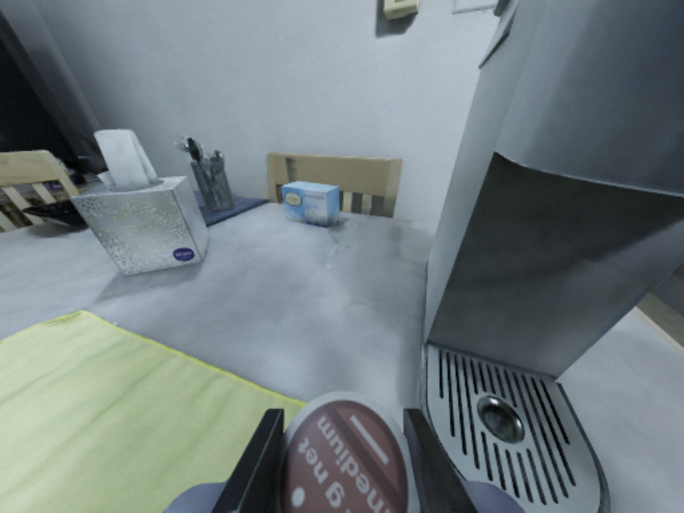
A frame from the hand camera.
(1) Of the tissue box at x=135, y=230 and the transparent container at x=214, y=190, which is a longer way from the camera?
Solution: The transparent container.
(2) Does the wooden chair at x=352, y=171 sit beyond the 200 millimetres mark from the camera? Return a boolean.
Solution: True
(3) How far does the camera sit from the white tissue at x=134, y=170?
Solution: 311 millimetres.
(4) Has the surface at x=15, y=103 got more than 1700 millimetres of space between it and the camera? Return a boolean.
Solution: False
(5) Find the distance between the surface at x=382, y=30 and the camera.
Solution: 469 millimetres.
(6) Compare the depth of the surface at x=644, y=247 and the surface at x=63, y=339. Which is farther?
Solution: The surface at x=63, y=339.
